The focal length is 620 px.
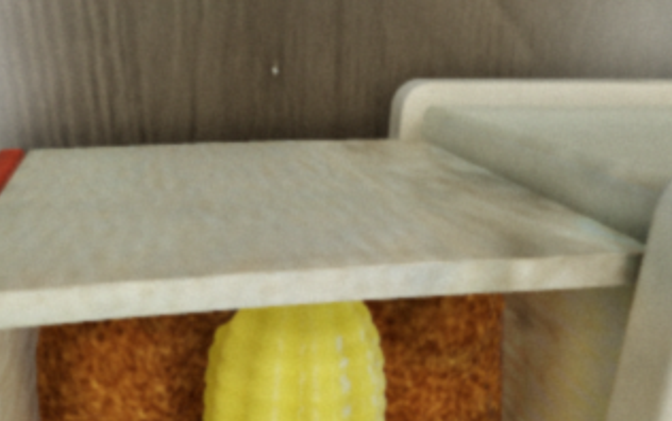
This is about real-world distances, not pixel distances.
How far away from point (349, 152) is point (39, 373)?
9.1 centimetres

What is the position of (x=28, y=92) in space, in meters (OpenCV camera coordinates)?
(-0.083, -0.032, 0.155)

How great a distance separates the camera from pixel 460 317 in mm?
132

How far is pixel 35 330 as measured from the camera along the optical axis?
0.394 feet

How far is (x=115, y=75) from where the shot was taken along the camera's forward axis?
16.0cm

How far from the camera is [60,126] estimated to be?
16.0 cm

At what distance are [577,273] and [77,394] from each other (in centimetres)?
9.0

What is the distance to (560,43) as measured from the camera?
19.9 centimetres

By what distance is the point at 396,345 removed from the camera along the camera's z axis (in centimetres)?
13.1

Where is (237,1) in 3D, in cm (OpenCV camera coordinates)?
(-2.8, -5.6, 16.5)

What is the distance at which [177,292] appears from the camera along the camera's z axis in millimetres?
84

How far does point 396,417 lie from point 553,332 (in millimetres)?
38

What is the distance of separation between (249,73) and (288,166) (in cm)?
4.1

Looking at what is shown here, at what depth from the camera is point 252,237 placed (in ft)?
0.328

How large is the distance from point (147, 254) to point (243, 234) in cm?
1.7

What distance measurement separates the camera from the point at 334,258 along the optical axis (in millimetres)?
94

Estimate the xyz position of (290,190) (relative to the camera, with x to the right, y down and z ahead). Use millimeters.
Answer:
(-11, -4, 126)
